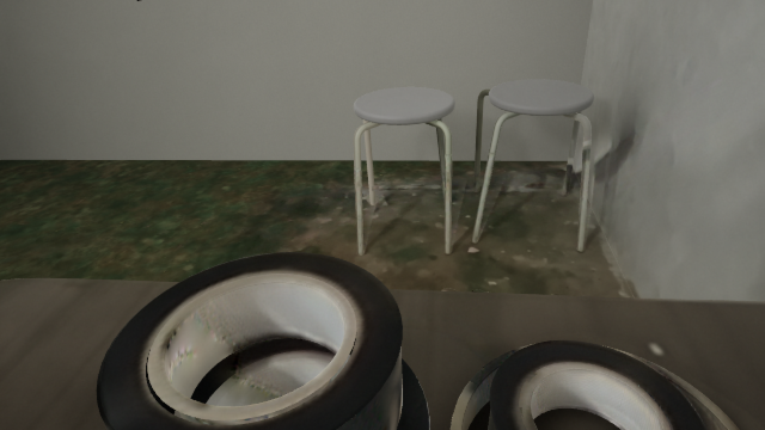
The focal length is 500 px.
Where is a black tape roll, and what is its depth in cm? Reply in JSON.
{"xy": [591, 373], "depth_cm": 16.2}
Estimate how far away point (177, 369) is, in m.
0.106
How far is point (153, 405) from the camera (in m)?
0.088
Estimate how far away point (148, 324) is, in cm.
10.7
